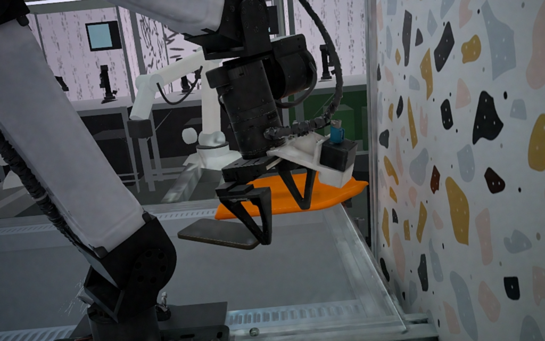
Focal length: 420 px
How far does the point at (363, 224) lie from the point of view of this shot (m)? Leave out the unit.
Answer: 0.946
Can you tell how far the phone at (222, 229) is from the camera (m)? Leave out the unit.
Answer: 0.730
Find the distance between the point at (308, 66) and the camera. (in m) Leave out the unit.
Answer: 0.518
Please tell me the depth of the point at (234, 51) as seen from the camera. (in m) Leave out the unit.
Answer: 0.450
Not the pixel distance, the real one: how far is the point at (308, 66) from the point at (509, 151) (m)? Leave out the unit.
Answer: 0.284
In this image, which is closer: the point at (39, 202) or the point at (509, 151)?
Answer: point at (509, 151)
